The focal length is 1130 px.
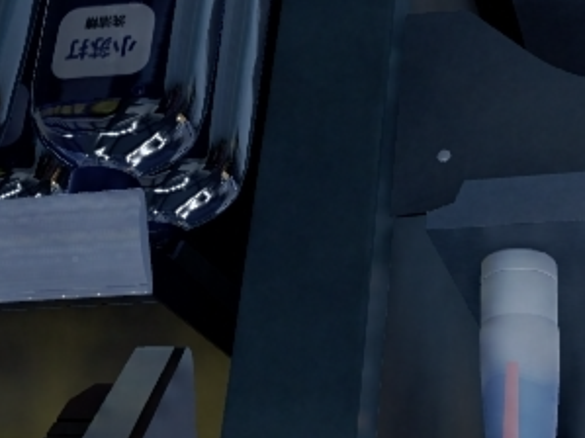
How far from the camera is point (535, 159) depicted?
0.469 m

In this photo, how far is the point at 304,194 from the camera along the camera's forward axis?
1.552 feet

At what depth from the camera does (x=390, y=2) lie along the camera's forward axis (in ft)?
1.642

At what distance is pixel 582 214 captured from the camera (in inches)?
17.73

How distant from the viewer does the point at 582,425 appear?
74.7 cm

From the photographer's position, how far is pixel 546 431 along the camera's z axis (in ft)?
1.472

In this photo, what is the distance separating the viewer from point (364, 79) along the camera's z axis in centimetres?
48.8

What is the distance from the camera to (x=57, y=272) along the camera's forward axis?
49.4 cm

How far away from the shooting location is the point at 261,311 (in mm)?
457

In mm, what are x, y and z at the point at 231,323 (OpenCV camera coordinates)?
(-29, 51, 567)

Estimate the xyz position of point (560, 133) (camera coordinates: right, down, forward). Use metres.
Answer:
(0.114, -0.036, 0.470)

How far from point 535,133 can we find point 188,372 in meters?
0.345

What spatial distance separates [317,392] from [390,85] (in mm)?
140

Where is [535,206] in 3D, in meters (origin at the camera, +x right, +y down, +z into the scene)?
(0.100, -0.005, 0.459)

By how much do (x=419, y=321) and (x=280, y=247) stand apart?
0.160m

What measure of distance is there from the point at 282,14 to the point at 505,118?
0.114 metres
